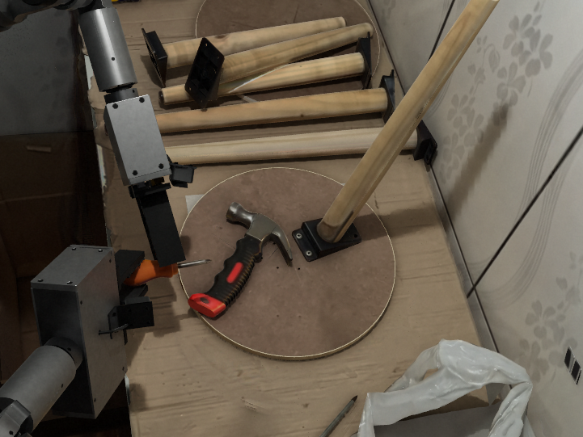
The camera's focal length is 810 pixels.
Query: Depth to the pale wooden leg seen at (290,149), please. [centimetres] Return JSON.
Result: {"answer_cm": 113.0}
Query: What depth would a depth sensor at the camera report for pixel (396,276)? [centimetres] Return JSON.
Result: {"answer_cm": 107.2}
Query: Under 200 cm from the camera, pixel (382,213)? Return JSON.
Result: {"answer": true}
